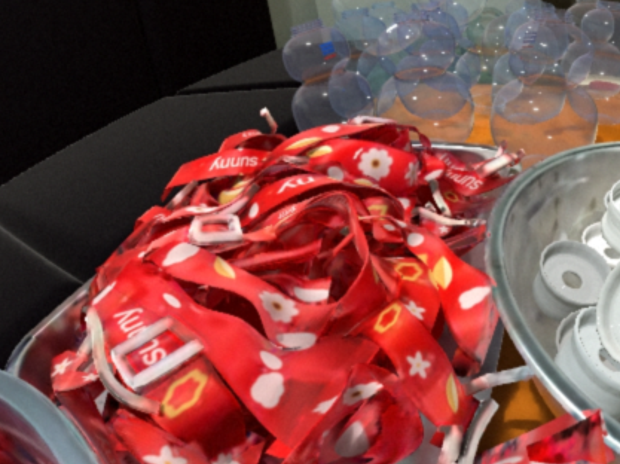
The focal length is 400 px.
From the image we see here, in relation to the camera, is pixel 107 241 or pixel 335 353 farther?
pixel 107 241

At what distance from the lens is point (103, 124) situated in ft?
2.99

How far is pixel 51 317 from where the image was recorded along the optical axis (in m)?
0.24

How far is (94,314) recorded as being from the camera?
16.6 cm

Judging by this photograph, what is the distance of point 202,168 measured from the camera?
0.972ft

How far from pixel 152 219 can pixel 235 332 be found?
0.15 metres

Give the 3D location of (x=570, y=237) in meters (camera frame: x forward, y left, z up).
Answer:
(0.235, -0.176, -0.008)

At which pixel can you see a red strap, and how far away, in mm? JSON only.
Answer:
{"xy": [161, 360], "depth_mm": 138}

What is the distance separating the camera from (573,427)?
0.09 m

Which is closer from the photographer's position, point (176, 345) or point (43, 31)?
point (176, 345)

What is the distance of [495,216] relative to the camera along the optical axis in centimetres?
18.7

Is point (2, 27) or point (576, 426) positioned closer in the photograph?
point (576, 426)

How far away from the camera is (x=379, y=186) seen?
0.757ft

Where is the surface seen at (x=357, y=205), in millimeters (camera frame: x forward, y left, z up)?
(195, -23, 13)

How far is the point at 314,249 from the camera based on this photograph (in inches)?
6.97

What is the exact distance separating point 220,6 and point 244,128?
79.5 cm

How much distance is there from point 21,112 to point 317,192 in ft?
2.70

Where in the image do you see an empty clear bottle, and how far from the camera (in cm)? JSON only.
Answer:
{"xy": [411, 58], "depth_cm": 32.7}

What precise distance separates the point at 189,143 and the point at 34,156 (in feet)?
1.52
